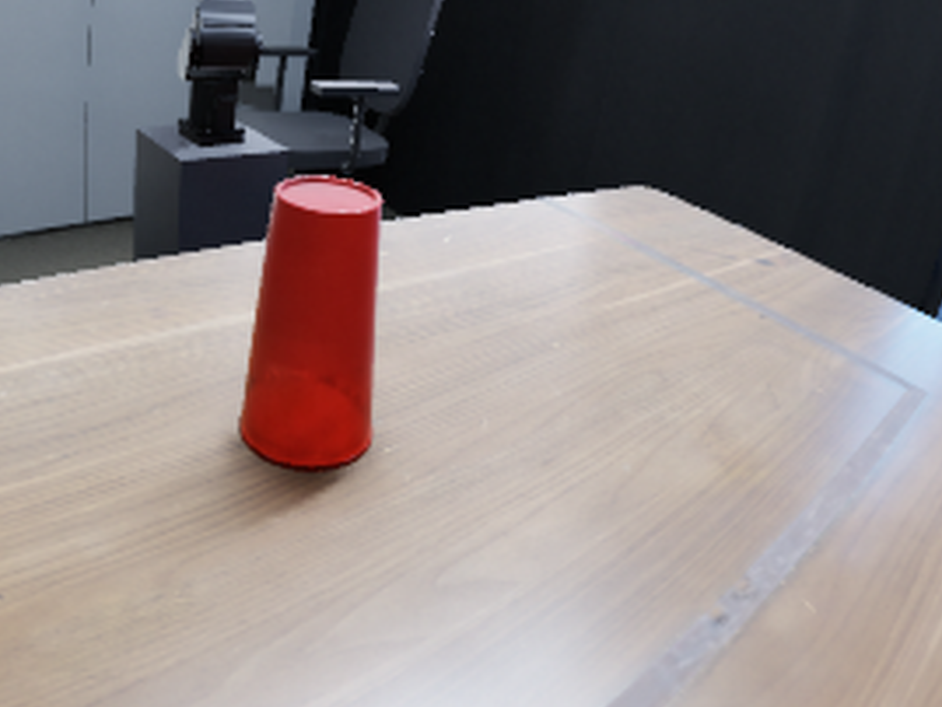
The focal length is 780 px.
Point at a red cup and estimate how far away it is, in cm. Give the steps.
Location: (292, 358)
Edges: (304, 471), (315, 175)
Span in pixels = sqrt((315 - 304)^2 + (471 - 175)^2) = 296 px
Physical span ≈ 15.0 cm
Distance from the camera = focal length * physical span / span in pixels = 780 * 15.0 / 296 = 39.5 cm
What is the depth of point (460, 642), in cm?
30.3
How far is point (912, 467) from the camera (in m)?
0.483
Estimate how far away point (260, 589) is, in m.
0.308
